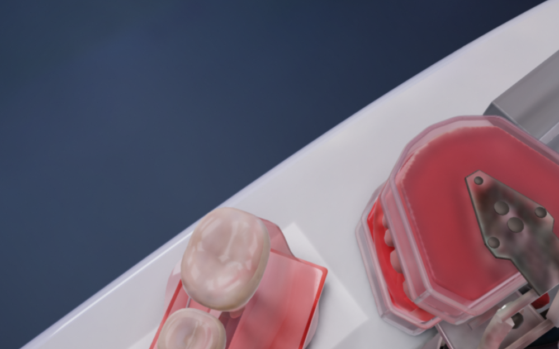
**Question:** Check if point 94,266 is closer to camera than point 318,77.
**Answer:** yes

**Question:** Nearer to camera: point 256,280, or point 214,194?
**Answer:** point 256,280

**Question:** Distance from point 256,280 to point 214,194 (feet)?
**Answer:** 4 feet

